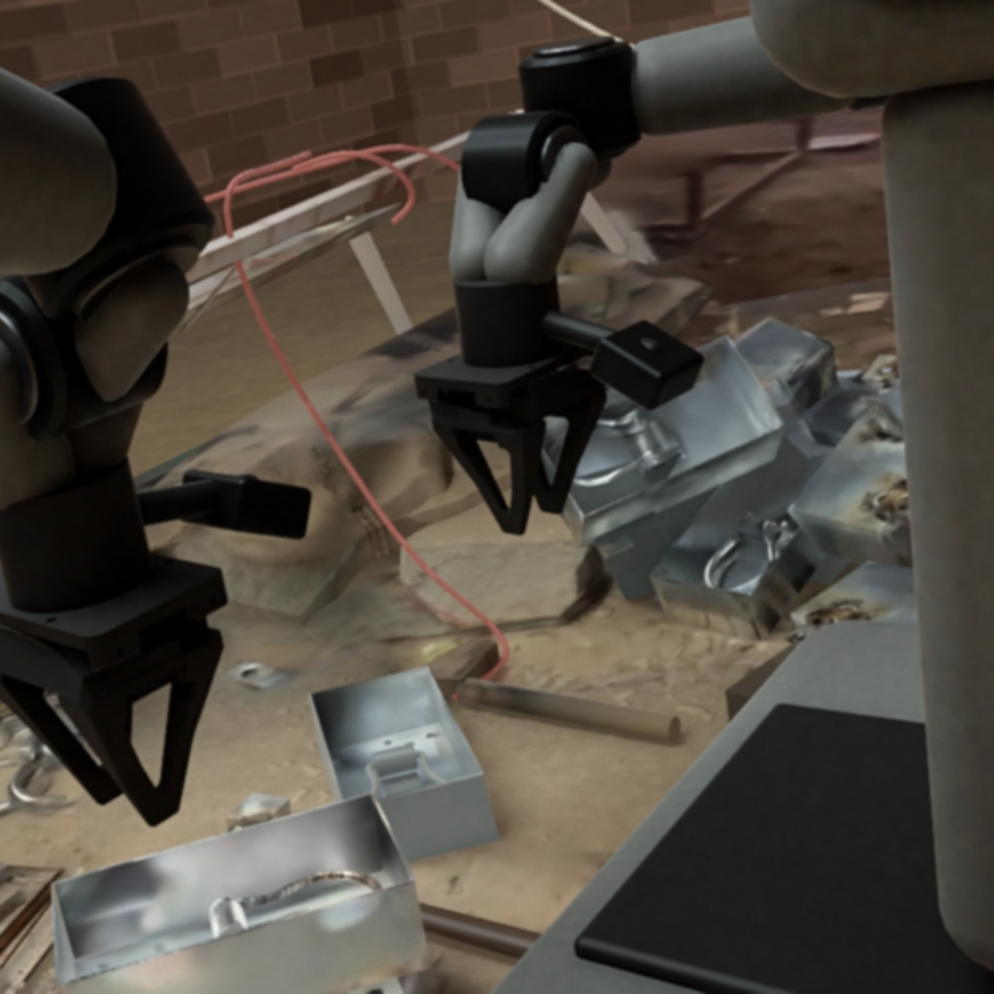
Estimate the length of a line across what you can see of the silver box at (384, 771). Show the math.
Actual span ≈ 10.2 cm
Endpoints: (330, 785), (471, 750)
Apparent span = √((471 - 330)² + (785 - 750)²) = 145 px
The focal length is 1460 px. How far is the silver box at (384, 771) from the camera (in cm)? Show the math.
Distance = focal length · actual span / apparent span = 1460 · 10.2 / 145 = 102.7 cm
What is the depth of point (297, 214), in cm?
112.9
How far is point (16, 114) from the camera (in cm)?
37.2
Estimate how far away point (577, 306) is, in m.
2.006
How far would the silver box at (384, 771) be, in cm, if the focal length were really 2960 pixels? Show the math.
Distance = focal length · actual span / apparent span = 2960 · 10.2 / 145 = 208.2 cm
